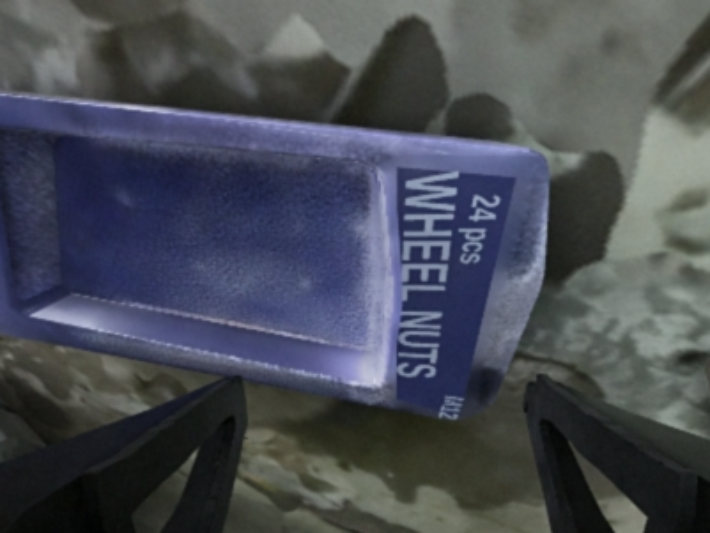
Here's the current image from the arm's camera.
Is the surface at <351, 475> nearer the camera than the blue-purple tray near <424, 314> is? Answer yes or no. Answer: no
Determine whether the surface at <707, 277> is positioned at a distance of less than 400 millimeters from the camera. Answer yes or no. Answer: yes
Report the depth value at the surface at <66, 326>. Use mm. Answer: approximately 252 millimeters
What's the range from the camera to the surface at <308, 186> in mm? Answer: approximately 181 millimeters
